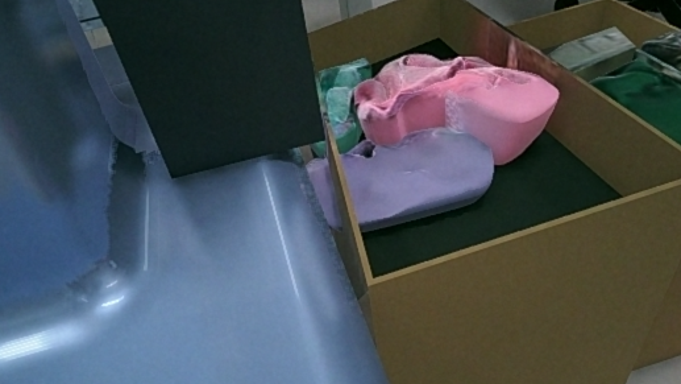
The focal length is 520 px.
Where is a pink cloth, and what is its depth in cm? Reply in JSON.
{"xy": [517, 108], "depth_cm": 50.0}
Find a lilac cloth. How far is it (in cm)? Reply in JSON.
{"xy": [461, 162], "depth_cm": 51.8}
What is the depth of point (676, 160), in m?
0.418
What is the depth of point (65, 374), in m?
0.325
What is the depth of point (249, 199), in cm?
42.1
